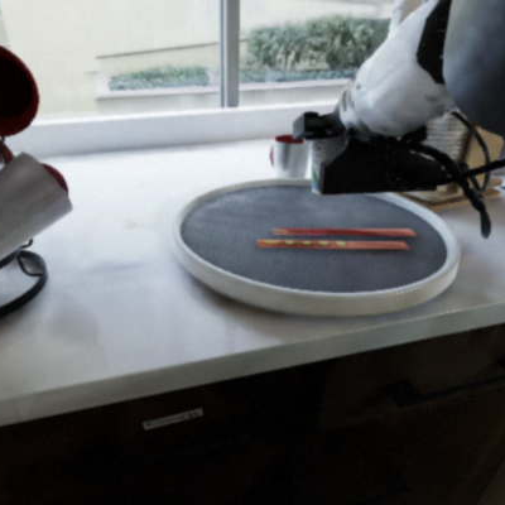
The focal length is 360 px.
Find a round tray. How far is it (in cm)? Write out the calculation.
Location: (222, 261)
Endpoints: (171, 223), (455, 274)
Span in the image = √((455 − 171)² + (274 − 223)²) = 289 px
Real span ≈ 42.0 cm
Depth = focal length × real span / span in the image = 360 × 42.0 / 289 = 52.3 cm
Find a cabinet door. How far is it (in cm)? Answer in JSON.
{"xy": [375, 451], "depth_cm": 56.7}
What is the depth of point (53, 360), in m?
0.390
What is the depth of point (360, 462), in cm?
57.3
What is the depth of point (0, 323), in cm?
44.7
